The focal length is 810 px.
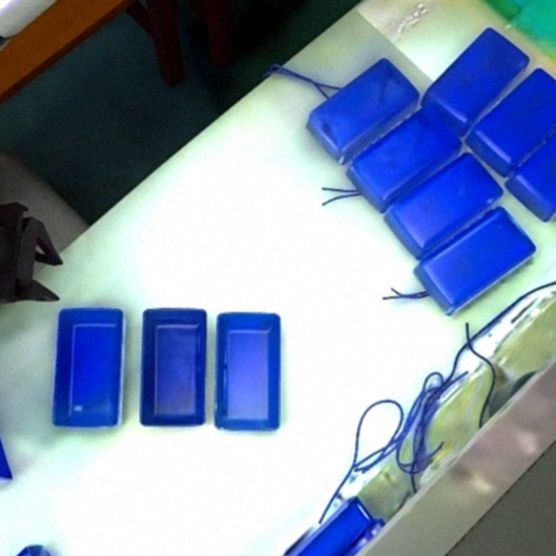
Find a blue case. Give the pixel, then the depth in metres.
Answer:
(91,362), 0.987 metres

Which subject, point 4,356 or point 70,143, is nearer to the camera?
point 4,356

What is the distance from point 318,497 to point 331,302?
241 millimetres

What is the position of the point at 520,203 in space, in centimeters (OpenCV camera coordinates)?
(31.8, -9.7, 106.8)

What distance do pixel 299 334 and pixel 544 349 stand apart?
1.011ft

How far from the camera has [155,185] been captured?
3.475ft

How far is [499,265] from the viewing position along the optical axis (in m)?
1.006

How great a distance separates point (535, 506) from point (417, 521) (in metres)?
0.084

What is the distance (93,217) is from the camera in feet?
6.070

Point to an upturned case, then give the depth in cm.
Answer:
[470,182], 103.7 cm

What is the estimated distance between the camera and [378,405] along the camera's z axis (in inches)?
38.80

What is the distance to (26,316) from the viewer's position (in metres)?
1.003

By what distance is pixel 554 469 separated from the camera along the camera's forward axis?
56.8 cm

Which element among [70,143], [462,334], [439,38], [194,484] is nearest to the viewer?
[194,484]

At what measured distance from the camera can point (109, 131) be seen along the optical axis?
1913 mm

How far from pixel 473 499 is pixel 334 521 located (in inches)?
13.30

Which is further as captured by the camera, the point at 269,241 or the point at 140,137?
the point at 140,137

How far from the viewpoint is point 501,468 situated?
1.855 ft

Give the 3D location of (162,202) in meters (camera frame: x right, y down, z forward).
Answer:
(-0.150, -0.098, 1.053)
